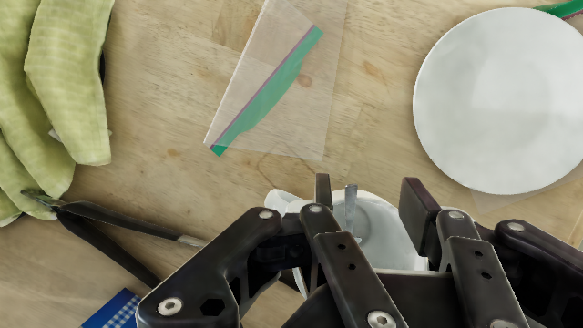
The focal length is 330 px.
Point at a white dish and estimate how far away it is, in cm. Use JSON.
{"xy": [467, 115], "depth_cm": 32.1}
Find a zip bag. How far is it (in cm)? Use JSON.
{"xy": [254, 106], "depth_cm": 33.7}
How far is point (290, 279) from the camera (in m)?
0.33
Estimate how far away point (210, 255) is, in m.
0.10
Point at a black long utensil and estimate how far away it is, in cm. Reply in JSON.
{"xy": [68, 218], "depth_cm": 34.0}
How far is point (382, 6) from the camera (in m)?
0.33
